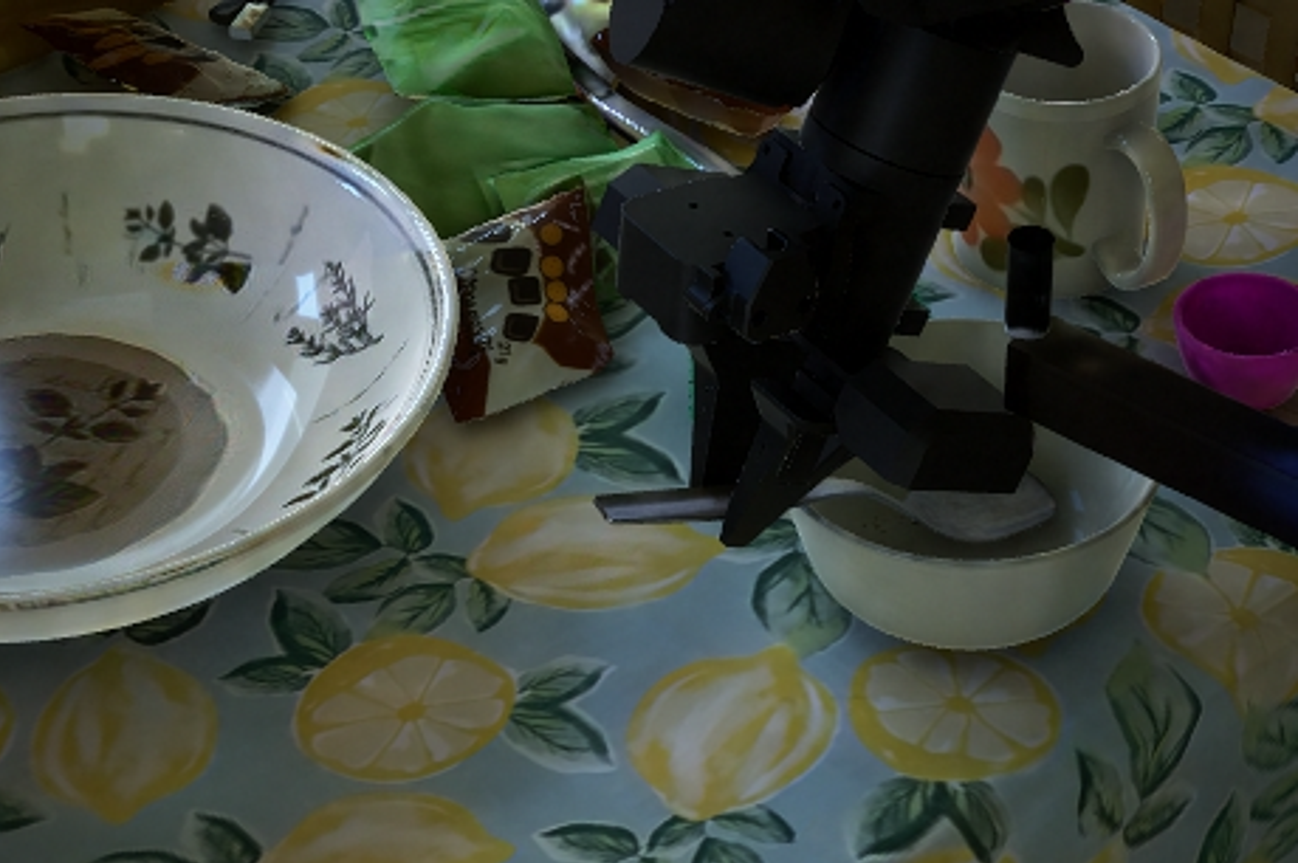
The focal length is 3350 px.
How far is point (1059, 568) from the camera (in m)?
1.177
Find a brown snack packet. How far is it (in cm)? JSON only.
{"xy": [548, 325], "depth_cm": 136.5}
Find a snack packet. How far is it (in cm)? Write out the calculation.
Pixel: (125, 49)
Opposite edges: (48, 17), (256, 105)
Apparent span = √((256 − 48)² + (105 − 17)²) = 226 px
Physical span ≈ 10.4 cm
Depth = focal length × physical span ÷ apparent span = 3350 × 10.4 ÷ 226 = 154.2 cm
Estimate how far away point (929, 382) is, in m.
1.097
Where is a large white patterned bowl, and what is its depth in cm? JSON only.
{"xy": [23, 373], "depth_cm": 136.5}
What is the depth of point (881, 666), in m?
1.225
